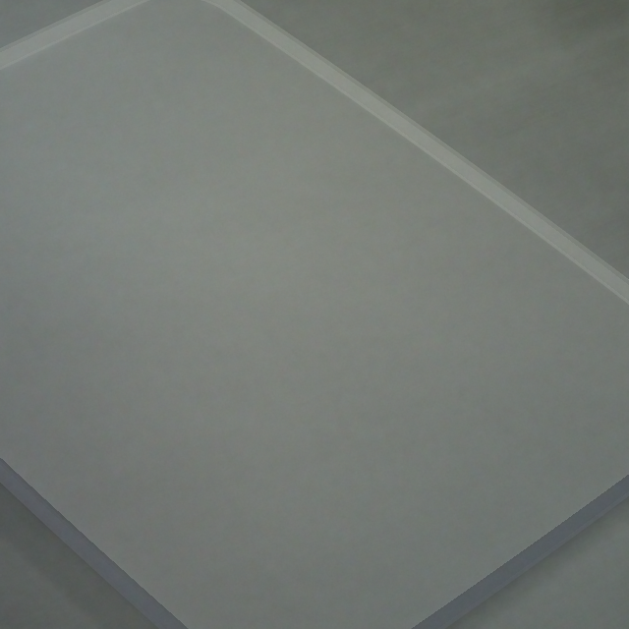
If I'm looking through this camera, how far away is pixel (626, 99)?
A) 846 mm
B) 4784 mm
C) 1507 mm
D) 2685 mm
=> A) 846 mm
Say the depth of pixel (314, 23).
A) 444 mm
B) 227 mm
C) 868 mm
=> C) 868 mm
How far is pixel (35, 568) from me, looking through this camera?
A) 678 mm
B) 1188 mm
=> A) 678 mm
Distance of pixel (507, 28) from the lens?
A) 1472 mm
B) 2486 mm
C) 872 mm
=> C) 872 mm
